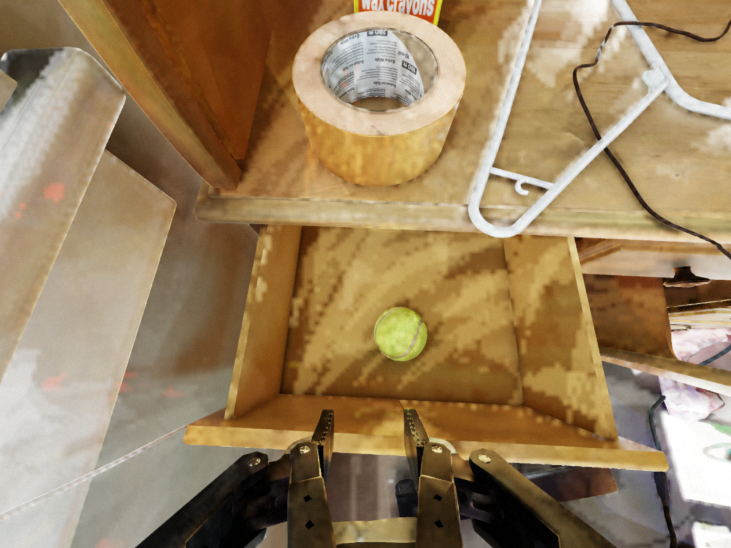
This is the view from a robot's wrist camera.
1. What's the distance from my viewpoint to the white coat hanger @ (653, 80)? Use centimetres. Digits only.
21.1
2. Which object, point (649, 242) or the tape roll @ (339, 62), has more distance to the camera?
point (649, 242)
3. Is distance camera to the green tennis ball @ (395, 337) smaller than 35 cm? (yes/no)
Yes.
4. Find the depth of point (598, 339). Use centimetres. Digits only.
48.0
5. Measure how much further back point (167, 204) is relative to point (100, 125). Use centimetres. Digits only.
7.4
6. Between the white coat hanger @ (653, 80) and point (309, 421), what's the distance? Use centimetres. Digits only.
42.5
